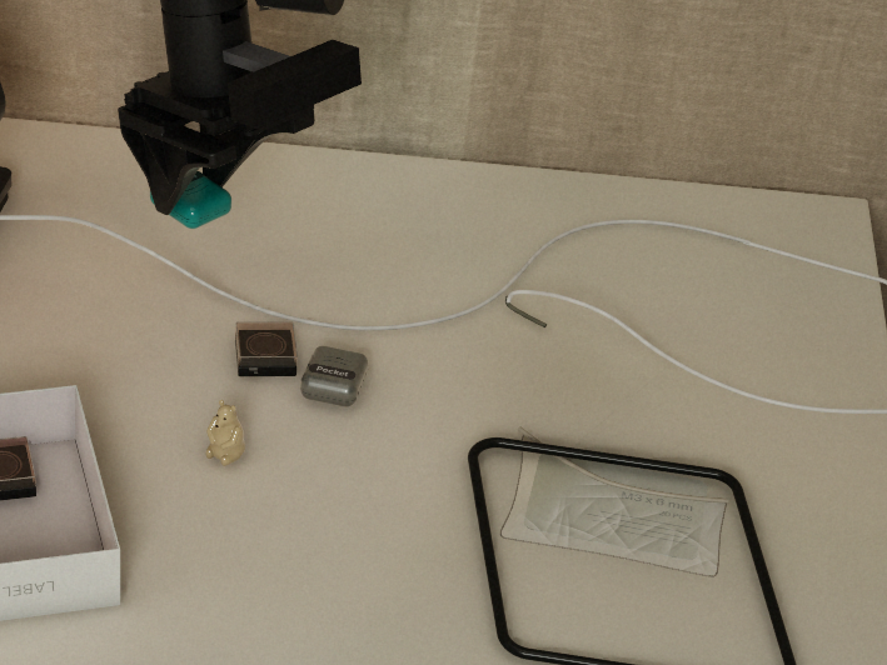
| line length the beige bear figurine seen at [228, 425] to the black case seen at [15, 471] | 0.5ft |
